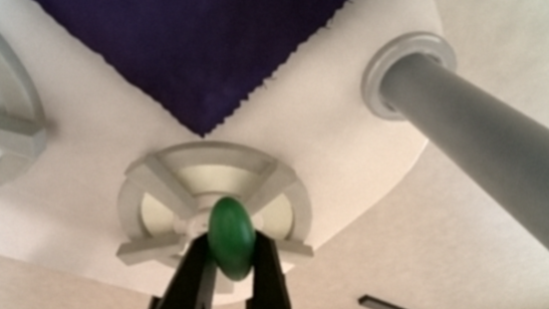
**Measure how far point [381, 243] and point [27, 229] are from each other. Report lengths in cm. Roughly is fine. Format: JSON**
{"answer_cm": 129}

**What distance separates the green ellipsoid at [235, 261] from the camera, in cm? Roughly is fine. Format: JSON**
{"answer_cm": 11}

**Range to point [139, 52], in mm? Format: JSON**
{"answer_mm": 99}

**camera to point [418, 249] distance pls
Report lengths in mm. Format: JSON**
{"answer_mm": 1266}

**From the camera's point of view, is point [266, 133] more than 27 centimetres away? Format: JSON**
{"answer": false}

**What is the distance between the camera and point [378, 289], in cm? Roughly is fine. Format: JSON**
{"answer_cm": 147}

